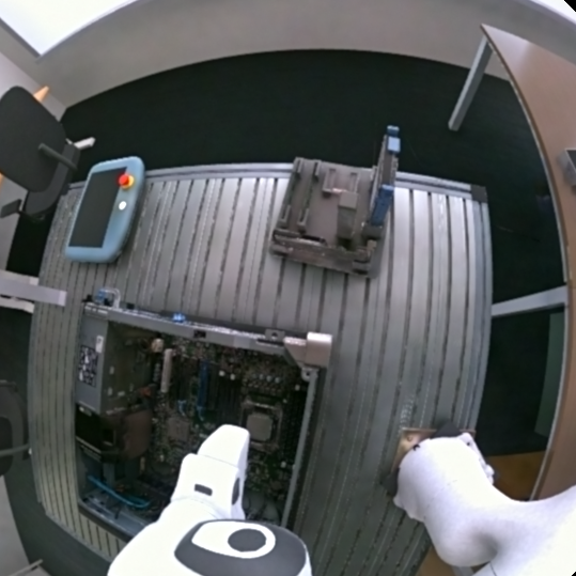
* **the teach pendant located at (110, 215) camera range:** 0.58 m.
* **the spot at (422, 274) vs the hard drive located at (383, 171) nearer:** The hard drive located at (383, 171).
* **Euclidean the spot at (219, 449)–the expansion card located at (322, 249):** 0.33 m.
